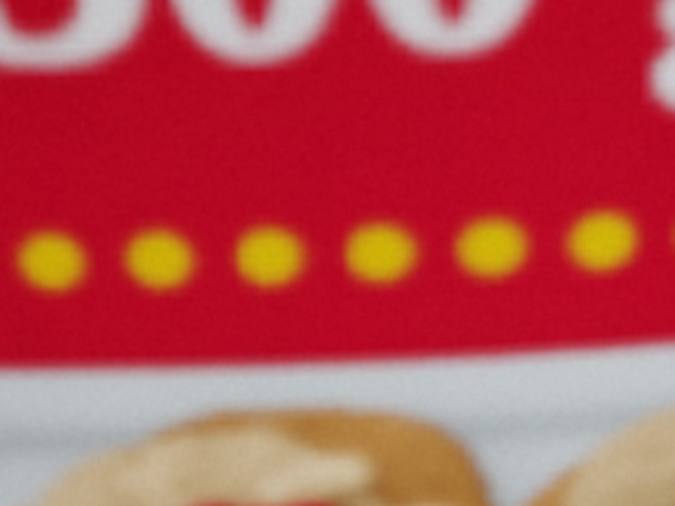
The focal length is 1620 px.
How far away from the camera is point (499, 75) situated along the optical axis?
5.8 centimetres

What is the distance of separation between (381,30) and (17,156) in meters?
0.014

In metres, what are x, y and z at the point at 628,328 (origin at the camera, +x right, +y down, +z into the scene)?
(0.011, 0.003, 0.061)

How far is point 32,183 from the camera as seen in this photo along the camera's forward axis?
6.1cm

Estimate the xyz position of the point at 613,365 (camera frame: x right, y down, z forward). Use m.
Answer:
(0.011, 0.004, 0.062)

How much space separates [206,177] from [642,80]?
0.64 inches

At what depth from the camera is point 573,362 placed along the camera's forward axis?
0.203ft

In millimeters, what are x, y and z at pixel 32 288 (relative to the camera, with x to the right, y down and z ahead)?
(-11, 1, 62)

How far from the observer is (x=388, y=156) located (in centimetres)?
5.9

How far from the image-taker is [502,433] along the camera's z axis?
0.207ft

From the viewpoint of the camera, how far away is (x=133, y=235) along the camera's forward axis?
0.200 feet

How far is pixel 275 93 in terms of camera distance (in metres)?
0.058

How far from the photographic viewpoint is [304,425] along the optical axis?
2.50 inches

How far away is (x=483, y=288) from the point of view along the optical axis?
0.199ft
